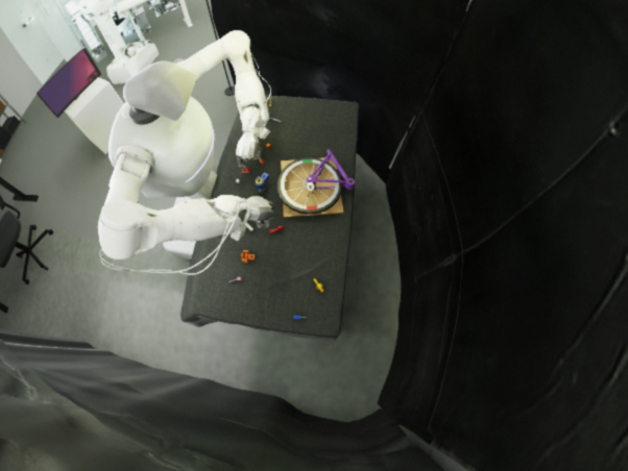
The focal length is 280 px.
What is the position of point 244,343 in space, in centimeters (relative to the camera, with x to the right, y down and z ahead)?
(-44.4, 69.8, 167.9)

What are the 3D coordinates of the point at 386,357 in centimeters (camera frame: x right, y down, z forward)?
(47.2, 79.3, 165.8)

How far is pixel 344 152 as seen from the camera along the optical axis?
4.229 feet

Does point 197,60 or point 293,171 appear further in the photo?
point 293,171

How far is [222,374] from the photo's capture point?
63.02 inches

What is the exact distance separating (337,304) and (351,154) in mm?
695

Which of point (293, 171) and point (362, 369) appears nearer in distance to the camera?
point (293, 171)

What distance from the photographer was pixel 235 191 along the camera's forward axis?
47.64 inches

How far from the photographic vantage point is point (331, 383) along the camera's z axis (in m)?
1.60

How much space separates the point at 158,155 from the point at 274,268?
1.986 ft

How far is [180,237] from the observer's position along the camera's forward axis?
65.2cm

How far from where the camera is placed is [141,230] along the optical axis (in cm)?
55.7

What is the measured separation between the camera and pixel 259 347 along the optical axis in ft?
5.49

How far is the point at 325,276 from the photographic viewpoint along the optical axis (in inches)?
42.71

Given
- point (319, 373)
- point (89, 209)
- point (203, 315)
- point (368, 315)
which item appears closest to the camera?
point (203, 315)

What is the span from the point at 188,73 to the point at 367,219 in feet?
5.12

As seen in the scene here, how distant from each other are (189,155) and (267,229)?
45.1 centimetres
